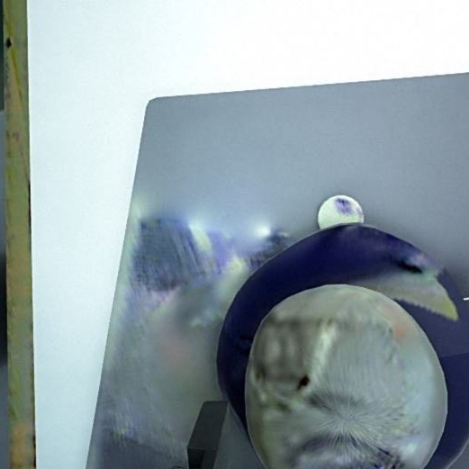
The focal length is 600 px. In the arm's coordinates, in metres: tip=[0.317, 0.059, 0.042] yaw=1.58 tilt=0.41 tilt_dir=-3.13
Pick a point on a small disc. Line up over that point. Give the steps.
Small disc: at (334, 211)
Where the gripper would land: (351, 413)
Gap right in the picture ≈ -0.004 m
Gap up in the picture ≈ 0.068 m
Picture right, in the arm's axes = (cos(yaw), sin(yaw)) = (cos(1.58), sin(1.58)) = (-0.009, 1.000)
Picture up, in the arm's axes = (-sin(yaw), cos(yaw)) = (-1.000, -0.009)
Move = gap right × picture right + gap up × picture up = -0.004 × (-0.009, 1.000) + 0.068 × (-1.000, -0.009) = (-0.068, -0.005) m
Target = tip + move = (0.317, 0.059) + (-0.068, -0.005) = (0.249, 0.054) m
Length of the move = √((-0.068)² + (-0.005)²) = 0.068 m
Already lined up (within 0.02 m)? 0.068 ≥ 0.02, so no
